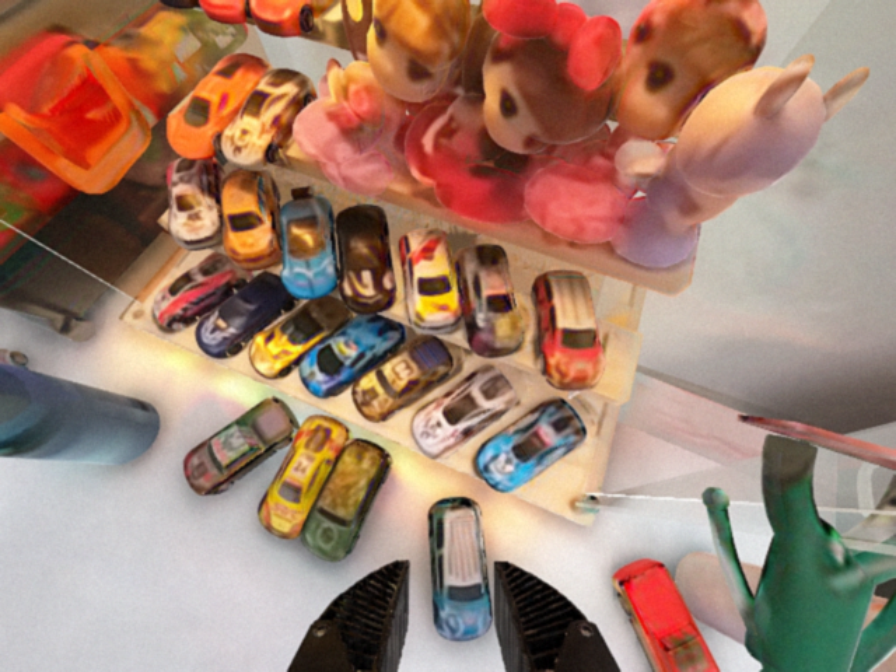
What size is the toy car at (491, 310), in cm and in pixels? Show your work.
Real span ≈ 6.5 cm
Edges: (481, 243), (499, 356)
Span in pixels = sqrt((499 - 481)^2 + (356 - 243)^2) = 114 px
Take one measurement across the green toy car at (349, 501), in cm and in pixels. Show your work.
Real span ≈ 3.1 cm
Edges: (320, 487), (370, 512)
Span in pixels = sqrt((370 - 320)^2 + (512 - 487)^2) = 56 px
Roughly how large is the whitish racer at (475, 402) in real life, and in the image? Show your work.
Real span ≈ 6.4 cm
Edges: (418, 446), (507, 379)
Span in pixels = sqrt((507 - 418)^2 + (446 - 379)^2) = 111 px
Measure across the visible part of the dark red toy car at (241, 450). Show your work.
Real span ≈ 3.1 cm
Edges: (225, 426), (254, 468)
Span in pixels = sqrt((254 - 225)^2 + (468 - 426)^2) = 51 px
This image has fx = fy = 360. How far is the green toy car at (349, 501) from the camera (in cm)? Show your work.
Depth = focal length * real span / span in pixels = 360 * 3.1 / 56 = 19.9 cm
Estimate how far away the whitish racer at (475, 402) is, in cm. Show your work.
Depth = focal length * real span / span in pixels = 360 * 6.4 / 111 = 20.8 cm
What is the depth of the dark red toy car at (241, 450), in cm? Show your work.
Depth = focal length * real span / span in pixels = 360 * 3.1 / 51 = 21.9 cm
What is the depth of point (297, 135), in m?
0.170
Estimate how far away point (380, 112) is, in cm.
16.9
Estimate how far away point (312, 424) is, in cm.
21.3
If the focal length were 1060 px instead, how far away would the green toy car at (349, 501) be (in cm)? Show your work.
Depth = focal length * real span / span in pixels = 1060 * 3.1 / 56 = 58.7 cm
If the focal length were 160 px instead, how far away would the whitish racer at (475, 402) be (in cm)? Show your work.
Depth = focal length * real span / span in pixels = 160 * 6.4 / 111 = 9.2 cm
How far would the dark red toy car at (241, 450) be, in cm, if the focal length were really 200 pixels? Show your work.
Depth = focal length * real span / span in pixels = 200 * 3.1 / 51 = 12.2 cm
